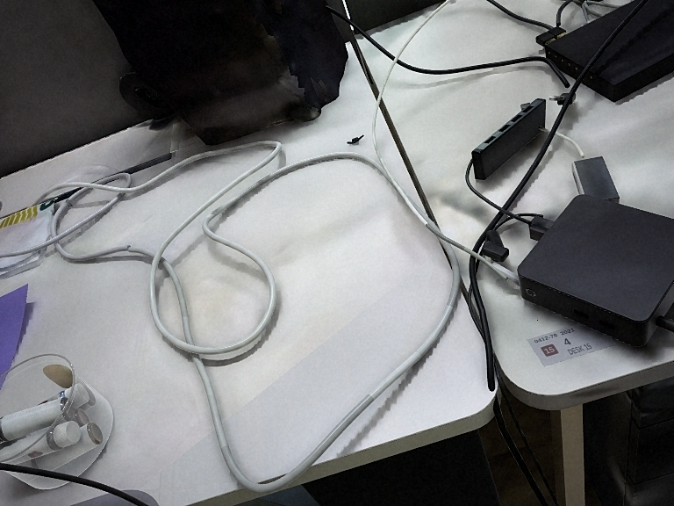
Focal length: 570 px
The range from the camera to the small computer at column 594, row 252 is forty-nine centimetres.
A straight line from the white cables at column 418, row 356 to the spot at column 440, row 55 would be fifty-five centimetres long.
The estimated depth of the white cables at column 418, row 356 from the camera is fifty-one centimetres.
